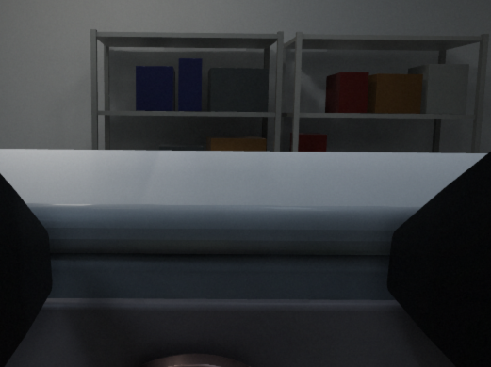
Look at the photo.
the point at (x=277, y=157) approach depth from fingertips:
0.11 m
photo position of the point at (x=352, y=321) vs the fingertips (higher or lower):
lower
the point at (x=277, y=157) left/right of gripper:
right
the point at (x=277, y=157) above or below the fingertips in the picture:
above
